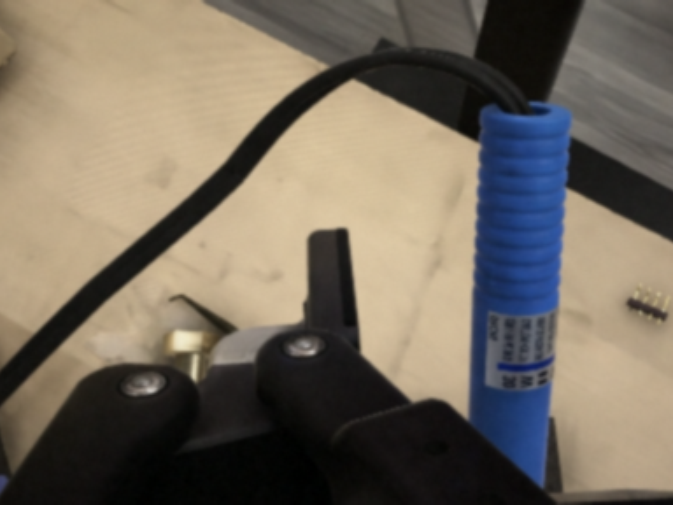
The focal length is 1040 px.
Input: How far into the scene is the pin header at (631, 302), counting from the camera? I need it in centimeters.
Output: ~35.3 cm.
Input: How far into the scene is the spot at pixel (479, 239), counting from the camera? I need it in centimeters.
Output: ~19.8 cm.
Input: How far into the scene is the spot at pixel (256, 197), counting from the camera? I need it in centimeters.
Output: ~36.7 cm.
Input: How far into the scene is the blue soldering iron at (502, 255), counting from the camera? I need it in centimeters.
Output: ~19.3 cm.
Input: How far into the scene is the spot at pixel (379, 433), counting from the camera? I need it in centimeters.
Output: ~9.7 cm.
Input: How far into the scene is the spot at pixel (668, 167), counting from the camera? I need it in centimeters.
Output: ~136.9 cm.
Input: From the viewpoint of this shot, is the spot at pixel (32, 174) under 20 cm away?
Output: No.
